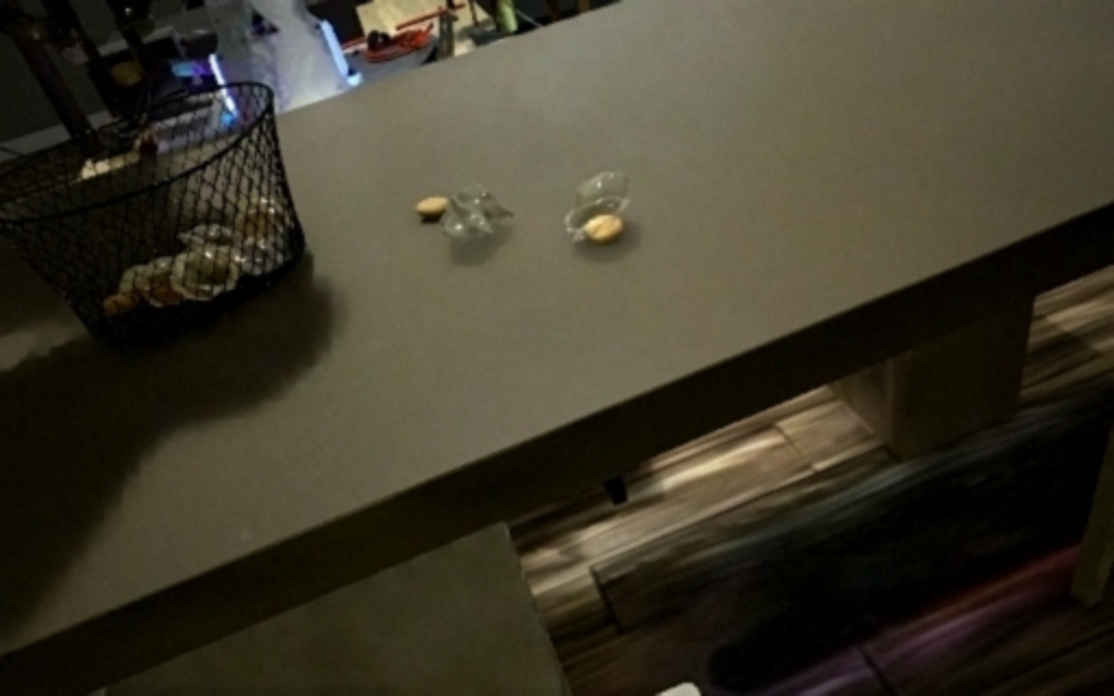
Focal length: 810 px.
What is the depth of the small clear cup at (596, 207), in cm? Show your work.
True size ≈ 5.0 cm
Opposite edges: (577, 241), (618, 169)
Size in pixels = √((618 − 577)² + (241 − 169)²) = 83 px
Distance from the camera = focal length × true size / size in pixels = 810 × 5.0 / 83 = 48.8 cm
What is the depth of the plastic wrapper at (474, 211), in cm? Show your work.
True size ≈ 4.3 cm
Opposite edges: (439, 223), (500, 203)
Size in pixels = √((500 − 439)² + (223 − 203)²) = 64 px
Distance from the camera = focal length × true size / size in pixels = 810 × 4.3 / 64 = 54.4 cm
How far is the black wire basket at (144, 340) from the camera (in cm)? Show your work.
True size ≈ 17.1 cm
Opposite edges: (37, 271), (284, 174)
Size in pixels = √((284 − 37)² + (271 − 174)²) = 265 px
Distance from the camera = focal length × true size / size in pixels = 810 × 17.1 / 265 = 52.3 cm
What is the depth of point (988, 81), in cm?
57.1
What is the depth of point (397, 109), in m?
0.80
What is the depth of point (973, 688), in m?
1.14
